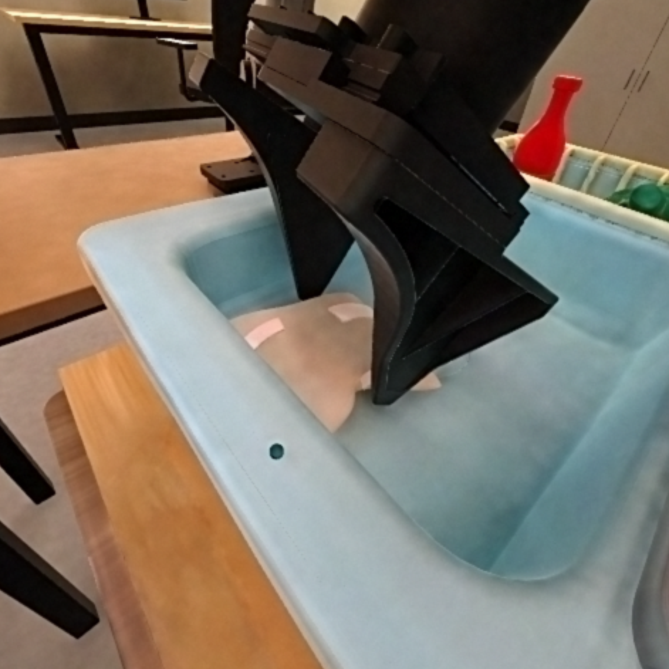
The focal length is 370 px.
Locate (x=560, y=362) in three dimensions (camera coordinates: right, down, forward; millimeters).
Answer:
(122, 13, 196)

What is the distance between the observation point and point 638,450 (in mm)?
101

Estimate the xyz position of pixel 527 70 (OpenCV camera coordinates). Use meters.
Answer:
(0.055, -0.075, 0.095)

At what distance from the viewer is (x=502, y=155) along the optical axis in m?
0.10

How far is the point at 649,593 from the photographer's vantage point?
68mm

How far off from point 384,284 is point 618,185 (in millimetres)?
303

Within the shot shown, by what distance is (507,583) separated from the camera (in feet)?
0.25

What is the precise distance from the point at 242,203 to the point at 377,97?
133 mm

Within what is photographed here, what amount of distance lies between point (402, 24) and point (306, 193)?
8.4 cm

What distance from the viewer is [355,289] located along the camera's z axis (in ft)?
0.76

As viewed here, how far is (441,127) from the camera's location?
83mm

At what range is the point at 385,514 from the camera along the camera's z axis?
0.08 m

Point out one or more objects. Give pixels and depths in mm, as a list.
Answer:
- red bottle (548, 141): 239 mm

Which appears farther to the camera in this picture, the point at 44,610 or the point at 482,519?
the point at 44,610

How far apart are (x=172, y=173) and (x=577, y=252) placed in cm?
50.0

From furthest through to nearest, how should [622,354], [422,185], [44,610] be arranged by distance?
[44,610], [622,354], [422,185]

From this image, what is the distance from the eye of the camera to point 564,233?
0.702 ft

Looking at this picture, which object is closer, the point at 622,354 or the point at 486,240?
the point at 486,240
